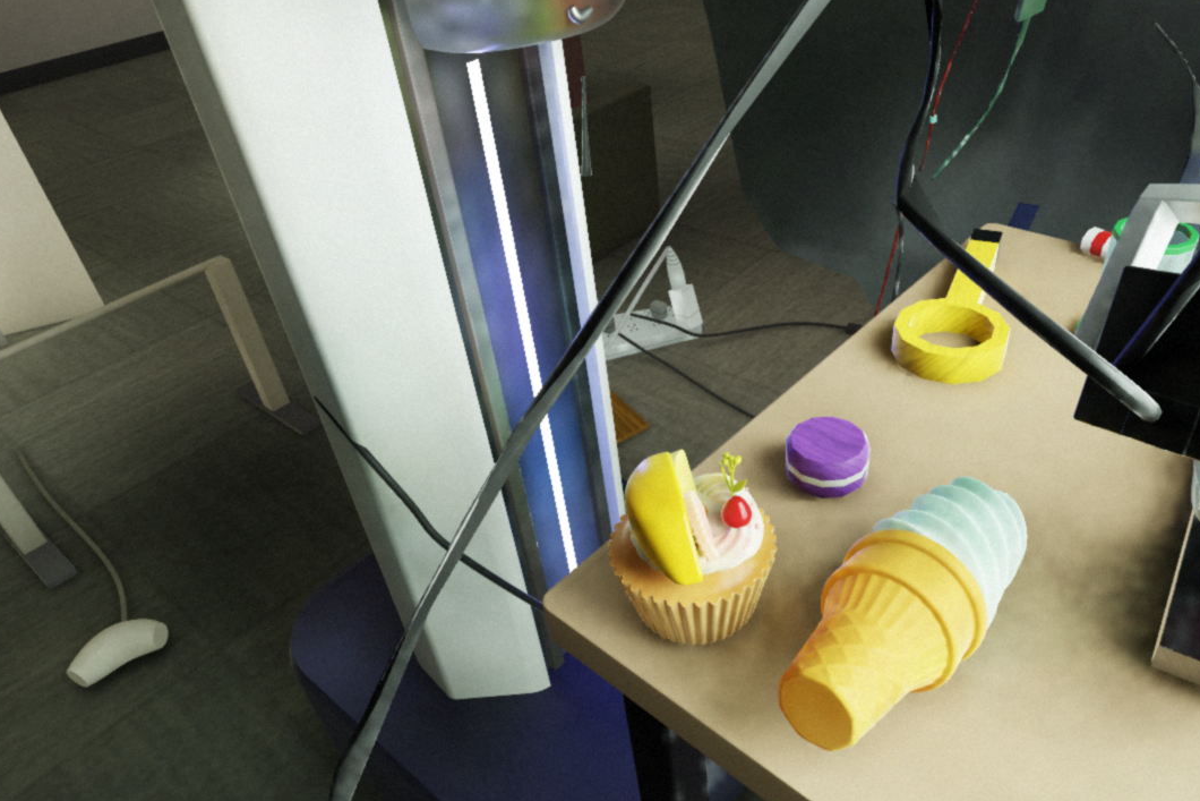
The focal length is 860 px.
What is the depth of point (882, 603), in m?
0.291
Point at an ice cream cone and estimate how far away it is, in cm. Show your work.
Pixel: (889, 611)
Edges: (839, 568), (964, 659)
Apparent size = sqrt((964 - 839)**2 + (659 - 568)**2) = 155 px
Physical size ~ 5.2 cm
Distance = focal length * physical size / apparent size = 860 * 5.2 / 155 = 28.9 cm
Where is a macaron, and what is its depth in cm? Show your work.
Pixel: (842, 458)
Edges: (785, 457), (869, 457)
Apparent size = 869 - 785 = 84 px
Physical size ~ 3.8 cm
Distance = focal length * physical size / apparent size = 860 * 3.8 / 84 = 38.9 cm
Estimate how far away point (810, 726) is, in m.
0.278
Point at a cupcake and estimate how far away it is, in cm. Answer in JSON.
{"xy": [687, 565], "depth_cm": 30.5}
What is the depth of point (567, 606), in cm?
36.5
